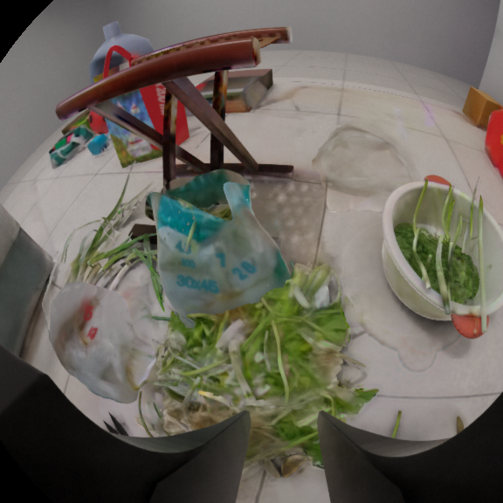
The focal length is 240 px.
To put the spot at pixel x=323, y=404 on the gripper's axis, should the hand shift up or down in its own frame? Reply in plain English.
In the gripper's own frame, pointing straight at the spot at pixel x=323, y=404 requires the gripper to move down.
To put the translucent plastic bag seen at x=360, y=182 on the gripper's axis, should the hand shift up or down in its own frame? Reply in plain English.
In the tool frame, the vertical direction toward the translucent plastic bag seen at x=360, y=182 is up.
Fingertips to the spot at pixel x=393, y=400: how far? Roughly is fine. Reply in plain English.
The spot at pixel x=393, y=400 sits 26 centimetres from the gripper's fingertips.
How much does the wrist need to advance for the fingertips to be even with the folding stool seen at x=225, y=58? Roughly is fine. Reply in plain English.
The along-axis distance from the fingertips to the folding stool seen at x=225, y=58 works out to 12 centimetres.
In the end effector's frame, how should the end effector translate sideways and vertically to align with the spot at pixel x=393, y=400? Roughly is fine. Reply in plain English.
To center the spot at pixel x=393, y=400 on the tool axis, the gripper moves 15 centimetres to the right and 17 centimetres down.
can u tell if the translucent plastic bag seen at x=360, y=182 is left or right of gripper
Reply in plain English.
With respect to the fingers, the translucent plastic bag seen at x=360, y=182 is located on the right.
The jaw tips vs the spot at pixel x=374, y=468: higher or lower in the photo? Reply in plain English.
The jaw tips are higher in the photo.
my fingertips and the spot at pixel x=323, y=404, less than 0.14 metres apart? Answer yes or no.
no
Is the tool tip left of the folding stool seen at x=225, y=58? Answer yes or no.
no
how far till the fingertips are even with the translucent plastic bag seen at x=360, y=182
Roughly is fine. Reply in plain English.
In the gripper's forward direction, the gap from the tips to the translucent plastic bag seen at x=360, y=182 measures 39 centimetres.
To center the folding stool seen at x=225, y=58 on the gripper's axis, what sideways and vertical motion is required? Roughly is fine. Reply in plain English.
To center the folding stool seen at x=225, y=58 on the tool axis, the gripper moves 5 centimetres to the left and 23 centimetres up.
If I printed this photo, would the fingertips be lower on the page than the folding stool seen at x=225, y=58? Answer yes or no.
Yes.
